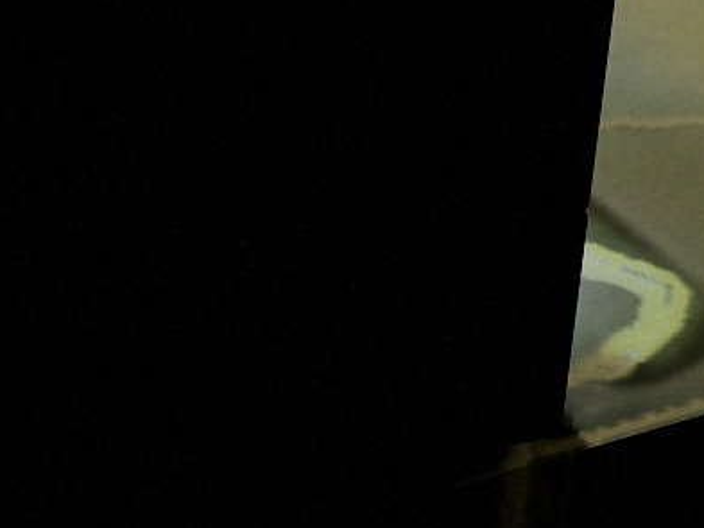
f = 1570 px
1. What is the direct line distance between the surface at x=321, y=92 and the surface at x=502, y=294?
That's roughly 52 millimetres.
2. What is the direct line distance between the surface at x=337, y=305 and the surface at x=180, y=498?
That's roughly 37 millimetres.
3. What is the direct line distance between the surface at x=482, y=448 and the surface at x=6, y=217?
That's roughly 95 millimetres.
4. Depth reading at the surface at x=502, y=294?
Maybe 219 millimetres.
